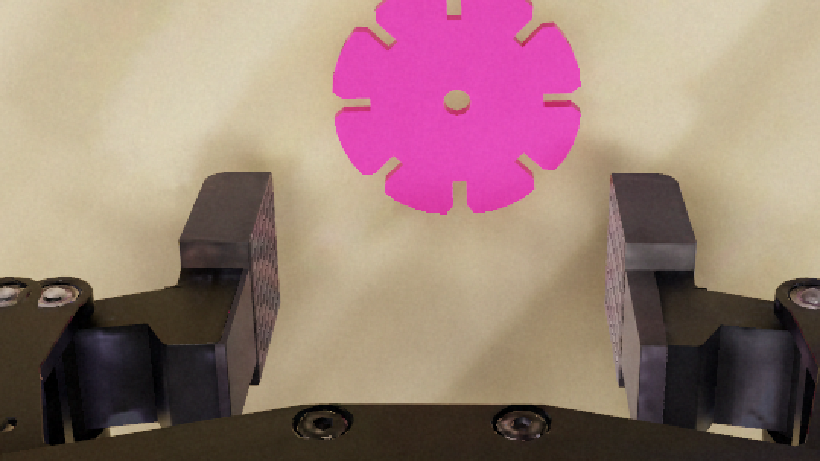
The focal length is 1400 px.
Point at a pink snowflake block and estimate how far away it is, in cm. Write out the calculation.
Pixel: (479, 66)
Edges: (339, 96), (542, 96)
Span in pixels = 542 - 339 = 203 px
Real span ~ 2.6 cm
Distance = focal length * real span / span in pixels = 1400 * 2.6 / 203 = 17.9 cm
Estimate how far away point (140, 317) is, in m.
0.141
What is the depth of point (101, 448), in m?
0.111
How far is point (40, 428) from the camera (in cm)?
11.9
